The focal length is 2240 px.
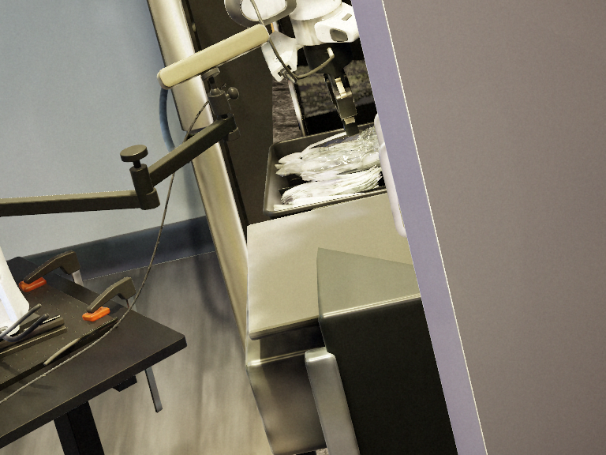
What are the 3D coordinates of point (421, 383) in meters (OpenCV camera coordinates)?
(0.129, 0.169, 2.425)

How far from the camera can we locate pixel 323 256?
2545 mm

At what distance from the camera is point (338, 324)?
239.1cm

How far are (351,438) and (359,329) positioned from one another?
131mm

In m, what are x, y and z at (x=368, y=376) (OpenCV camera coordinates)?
(0.071, 0.161, 2.419)

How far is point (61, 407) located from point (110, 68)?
2133 mm

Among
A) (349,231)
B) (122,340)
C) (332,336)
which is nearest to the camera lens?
(332,336)

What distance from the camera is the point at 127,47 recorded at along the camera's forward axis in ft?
17.92

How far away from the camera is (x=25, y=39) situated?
5.45m

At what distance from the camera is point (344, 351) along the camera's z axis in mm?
2405

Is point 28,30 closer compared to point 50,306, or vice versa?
point 50,306

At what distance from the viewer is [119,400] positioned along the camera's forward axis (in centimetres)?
505.2

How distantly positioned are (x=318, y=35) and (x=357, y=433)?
4.098 ft

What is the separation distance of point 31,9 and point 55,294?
69.10 inches

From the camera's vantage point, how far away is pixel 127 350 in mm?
3570

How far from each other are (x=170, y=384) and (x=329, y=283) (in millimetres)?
2640

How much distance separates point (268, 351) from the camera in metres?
2.46

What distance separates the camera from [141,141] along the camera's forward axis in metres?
5.56

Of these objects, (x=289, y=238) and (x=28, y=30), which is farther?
(x=28, y=30)

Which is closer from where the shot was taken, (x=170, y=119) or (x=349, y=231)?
(x=349, y=231)

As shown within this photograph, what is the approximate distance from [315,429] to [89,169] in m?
3.18

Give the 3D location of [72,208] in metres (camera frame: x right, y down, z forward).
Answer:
(-0.325, -0.027, 3.154)

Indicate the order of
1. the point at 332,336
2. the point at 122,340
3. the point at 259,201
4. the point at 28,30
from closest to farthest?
the point at 332,336 → the point at 122,340 → the point at 259,201 → the point at 28,30
